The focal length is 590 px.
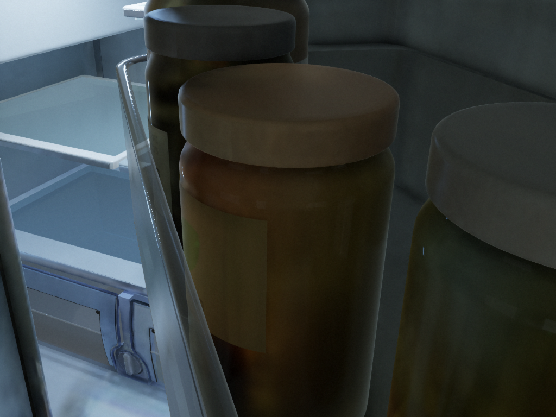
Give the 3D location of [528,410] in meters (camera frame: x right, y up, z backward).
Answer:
(0.045, -0.036, -0.105)

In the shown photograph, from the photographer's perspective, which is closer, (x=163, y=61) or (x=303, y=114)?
(x=303, y=114)

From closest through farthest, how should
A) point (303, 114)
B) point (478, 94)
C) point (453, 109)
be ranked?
1. point (303, 114)
2. point (478, 94)
3. point (453, 109)

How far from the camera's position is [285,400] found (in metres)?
0.182

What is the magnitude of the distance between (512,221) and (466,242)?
14 millimetres

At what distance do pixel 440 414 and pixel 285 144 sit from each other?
2.77 inches

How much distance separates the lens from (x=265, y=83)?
177 mm

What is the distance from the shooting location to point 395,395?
14.0 cm

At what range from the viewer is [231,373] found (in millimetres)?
183

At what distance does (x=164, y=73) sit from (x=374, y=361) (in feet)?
0.471

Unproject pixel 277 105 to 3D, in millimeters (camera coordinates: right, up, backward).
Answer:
(0, 28, -156)

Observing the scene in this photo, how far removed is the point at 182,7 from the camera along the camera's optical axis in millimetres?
243

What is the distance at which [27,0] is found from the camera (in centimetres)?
90.8

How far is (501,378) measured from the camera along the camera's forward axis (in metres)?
0.106

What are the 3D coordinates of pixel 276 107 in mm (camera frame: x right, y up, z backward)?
(-1, 26, -154)

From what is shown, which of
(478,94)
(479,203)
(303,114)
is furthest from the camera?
(478,94)

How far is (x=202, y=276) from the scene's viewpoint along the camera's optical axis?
0.571ft

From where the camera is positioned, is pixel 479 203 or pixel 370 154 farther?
pixel 370 154

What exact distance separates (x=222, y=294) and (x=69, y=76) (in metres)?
1.320

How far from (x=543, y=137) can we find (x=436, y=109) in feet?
0.811

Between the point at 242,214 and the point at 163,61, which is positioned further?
the point at 163,61

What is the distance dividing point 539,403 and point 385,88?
0.099m

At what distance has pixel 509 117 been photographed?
0.128 m
